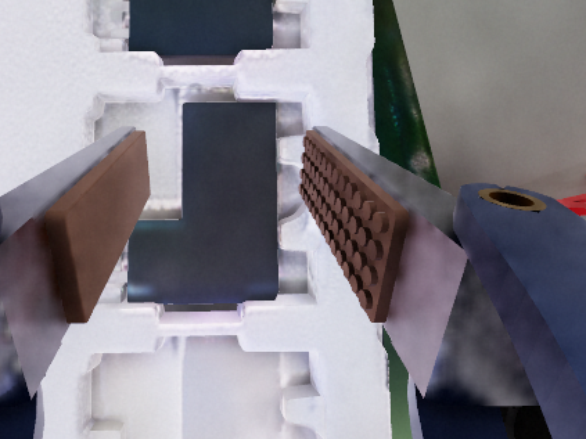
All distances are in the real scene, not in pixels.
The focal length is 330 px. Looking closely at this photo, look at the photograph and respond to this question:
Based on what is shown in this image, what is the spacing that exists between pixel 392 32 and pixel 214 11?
6.69 inches

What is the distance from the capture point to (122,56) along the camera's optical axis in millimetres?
112

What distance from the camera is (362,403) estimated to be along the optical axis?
142mm

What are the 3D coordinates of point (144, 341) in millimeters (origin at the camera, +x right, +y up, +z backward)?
(-58, -45, -121)

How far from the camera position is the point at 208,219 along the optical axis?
0.128 m

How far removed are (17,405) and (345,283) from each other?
0.112 meters

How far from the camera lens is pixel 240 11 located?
126mm

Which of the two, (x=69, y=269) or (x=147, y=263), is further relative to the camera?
(x=147, y=263)

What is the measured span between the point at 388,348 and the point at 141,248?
0.196m

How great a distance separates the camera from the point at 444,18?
3.637ft

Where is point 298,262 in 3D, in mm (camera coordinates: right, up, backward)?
(-2, -16, -142)

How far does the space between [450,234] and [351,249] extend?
0.072 feet

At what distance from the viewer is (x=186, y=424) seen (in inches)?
5.30

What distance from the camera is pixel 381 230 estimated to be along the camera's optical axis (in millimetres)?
54

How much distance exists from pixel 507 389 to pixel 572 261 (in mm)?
26

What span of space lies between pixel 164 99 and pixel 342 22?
0.078 metres

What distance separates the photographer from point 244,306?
13.0 cm

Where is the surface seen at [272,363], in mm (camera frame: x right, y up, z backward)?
(-13, -55, -141)

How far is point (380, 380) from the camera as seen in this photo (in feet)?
0.469
